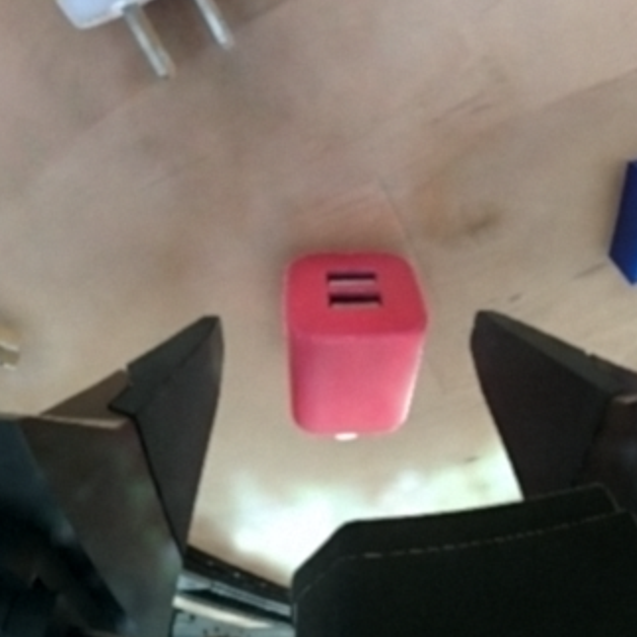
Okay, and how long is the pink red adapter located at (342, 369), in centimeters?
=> My estimate is 4.9 centimeters.
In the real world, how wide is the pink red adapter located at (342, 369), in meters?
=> About 0.031 meters across.
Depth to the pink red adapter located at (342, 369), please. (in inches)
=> About 4.0 inches.
